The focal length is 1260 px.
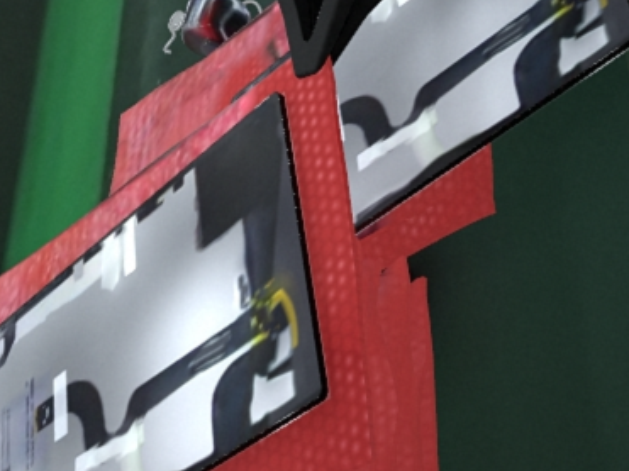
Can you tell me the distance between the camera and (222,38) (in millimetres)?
823

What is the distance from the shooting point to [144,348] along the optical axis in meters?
0.554

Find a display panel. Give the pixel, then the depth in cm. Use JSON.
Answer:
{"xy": [128, 426], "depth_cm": 54.3}

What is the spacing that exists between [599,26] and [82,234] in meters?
0.276

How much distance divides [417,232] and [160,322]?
142 mm

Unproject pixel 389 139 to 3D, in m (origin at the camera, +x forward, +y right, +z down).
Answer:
(0.625, 0.037, -0.047)

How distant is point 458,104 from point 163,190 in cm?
14.5

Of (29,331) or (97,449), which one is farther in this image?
(29,331)

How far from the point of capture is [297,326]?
0.482m

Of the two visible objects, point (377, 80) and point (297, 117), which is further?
point (377, 80)

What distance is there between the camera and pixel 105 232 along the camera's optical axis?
0.630 m

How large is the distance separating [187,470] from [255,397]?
45 millimetres

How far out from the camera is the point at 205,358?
0.518m

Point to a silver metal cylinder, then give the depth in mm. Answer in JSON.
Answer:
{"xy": [224, 21], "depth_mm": 815}

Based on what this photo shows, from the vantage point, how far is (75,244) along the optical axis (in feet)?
2.132

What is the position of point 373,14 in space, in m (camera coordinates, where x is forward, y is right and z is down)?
(0.679, 0.032, -0.119)

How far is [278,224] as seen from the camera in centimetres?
51.3

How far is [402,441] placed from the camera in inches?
21.73
